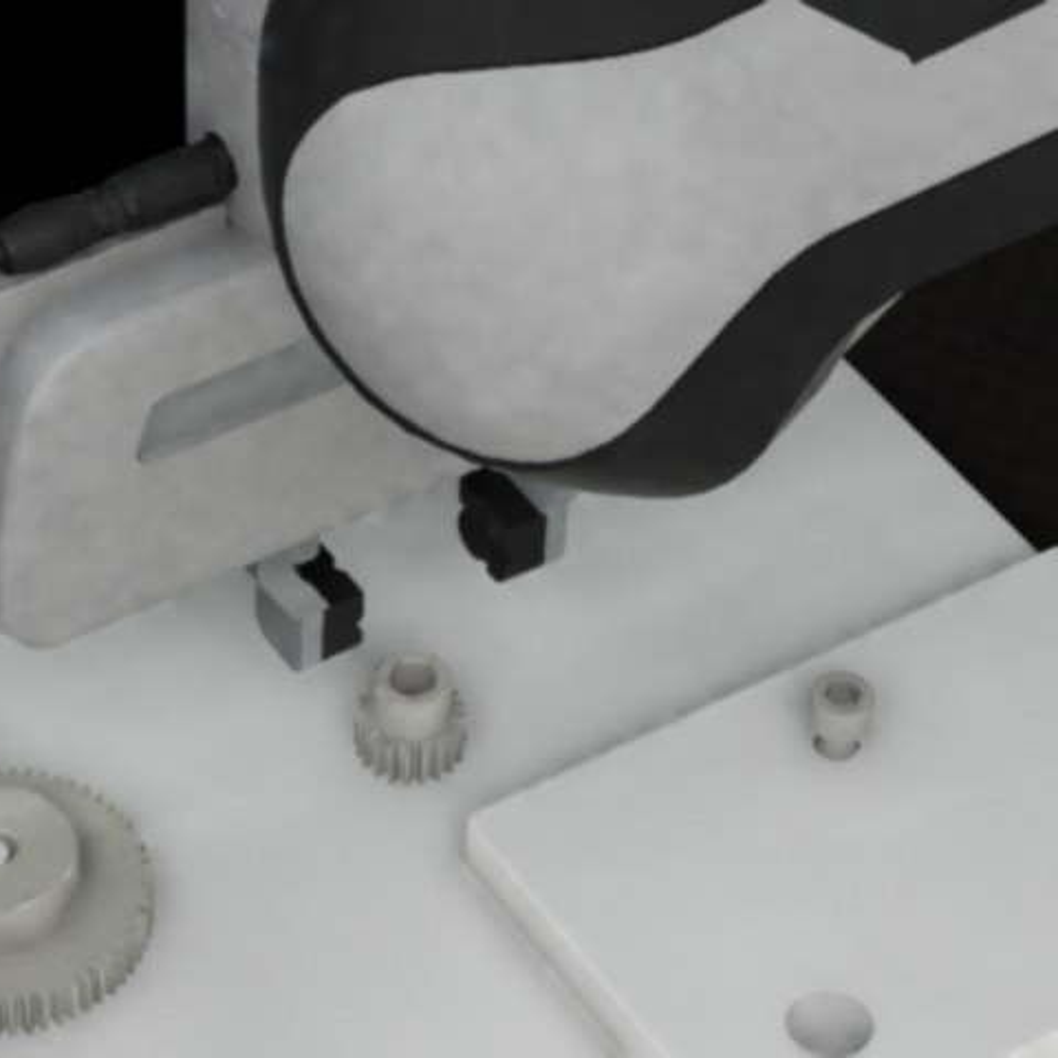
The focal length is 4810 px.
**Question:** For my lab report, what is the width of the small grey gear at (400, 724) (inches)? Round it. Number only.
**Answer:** 1

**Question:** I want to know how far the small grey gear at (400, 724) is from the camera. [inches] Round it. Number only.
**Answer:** 38

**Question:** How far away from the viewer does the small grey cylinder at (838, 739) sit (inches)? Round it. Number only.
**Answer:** 38

